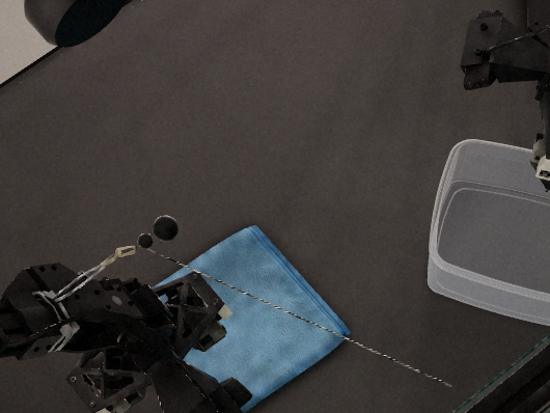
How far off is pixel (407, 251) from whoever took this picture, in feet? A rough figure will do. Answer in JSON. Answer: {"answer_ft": 7}
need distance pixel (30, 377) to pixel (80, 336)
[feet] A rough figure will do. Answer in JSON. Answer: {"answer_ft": 1}
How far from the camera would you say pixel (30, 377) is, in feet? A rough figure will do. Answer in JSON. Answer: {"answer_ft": 7}
